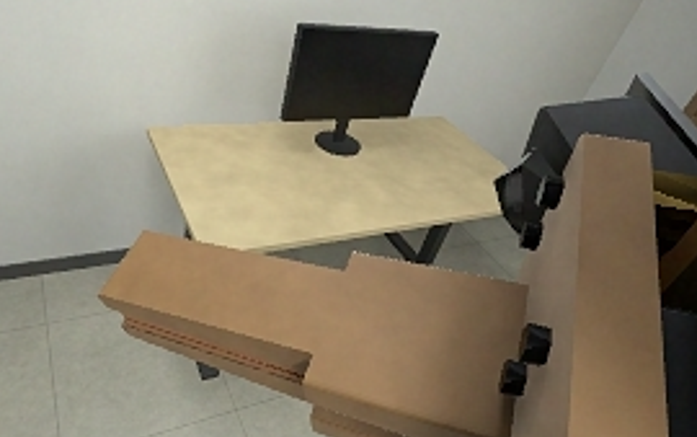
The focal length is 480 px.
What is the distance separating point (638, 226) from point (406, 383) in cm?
2.8

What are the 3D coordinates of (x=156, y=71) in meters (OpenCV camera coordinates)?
(-0.744, -0.536, 1.723)

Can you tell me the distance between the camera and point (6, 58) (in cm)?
144.0

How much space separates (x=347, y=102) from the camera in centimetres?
190.9

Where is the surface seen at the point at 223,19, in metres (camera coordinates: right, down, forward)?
(-0.494, -0.716, 1.747)

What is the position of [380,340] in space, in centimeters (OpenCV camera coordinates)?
(0.3, 1.5, 6.0)

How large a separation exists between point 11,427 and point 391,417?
1.932m

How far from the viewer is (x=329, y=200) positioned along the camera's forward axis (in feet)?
5.621

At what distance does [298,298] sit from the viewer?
6.5 centimetres

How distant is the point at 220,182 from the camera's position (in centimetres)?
162.3

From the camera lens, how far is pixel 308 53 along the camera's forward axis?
1.688 meters

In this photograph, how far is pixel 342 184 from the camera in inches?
71.60

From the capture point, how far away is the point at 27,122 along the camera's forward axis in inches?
62.28

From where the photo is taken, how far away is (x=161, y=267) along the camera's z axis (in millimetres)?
71
